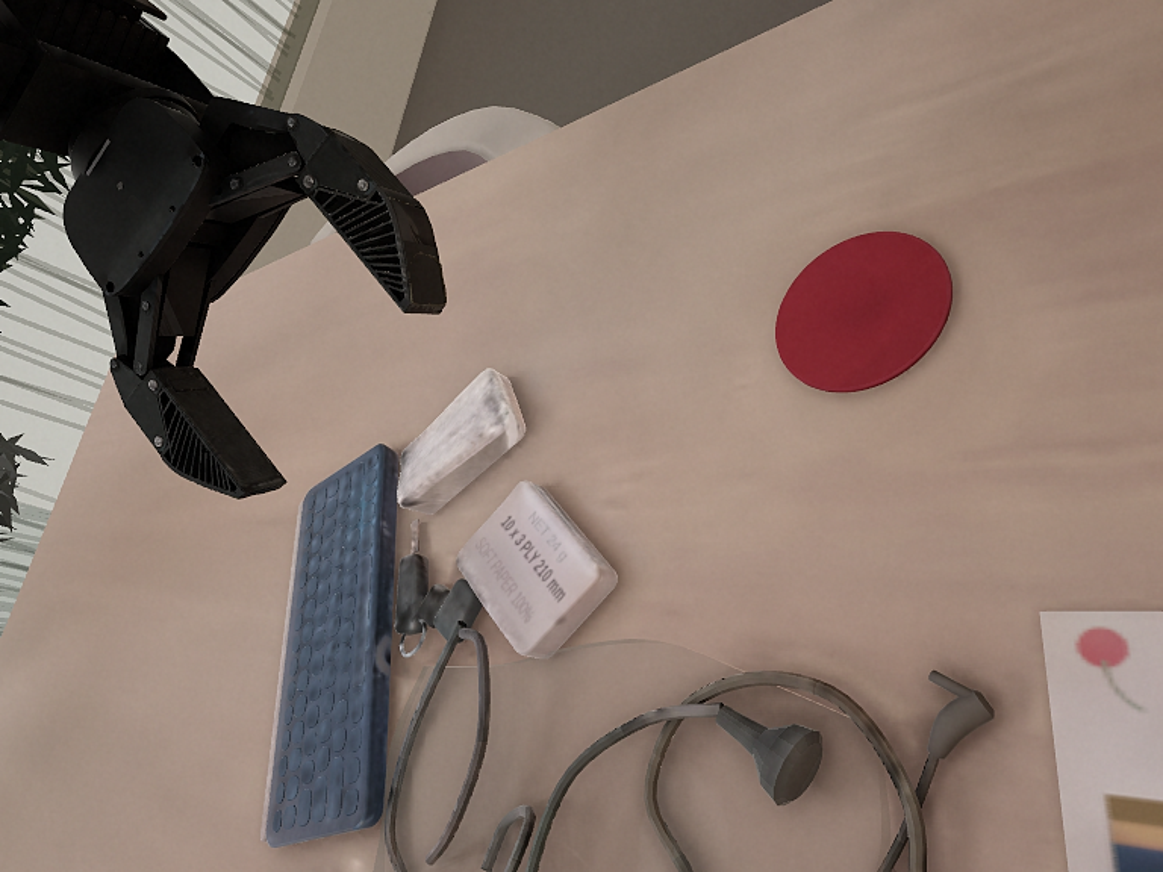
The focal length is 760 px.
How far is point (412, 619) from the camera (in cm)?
51.6
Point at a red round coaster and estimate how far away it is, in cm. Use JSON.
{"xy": [889, 294], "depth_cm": 38.0}
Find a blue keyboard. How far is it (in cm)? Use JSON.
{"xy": [344, 733], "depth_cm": 51.4}
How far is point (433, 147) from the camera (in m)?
0.909
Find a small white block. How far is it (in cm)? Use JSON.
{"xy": [427, 471], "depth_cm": 54.2}
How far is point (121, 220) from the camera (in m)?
0.305
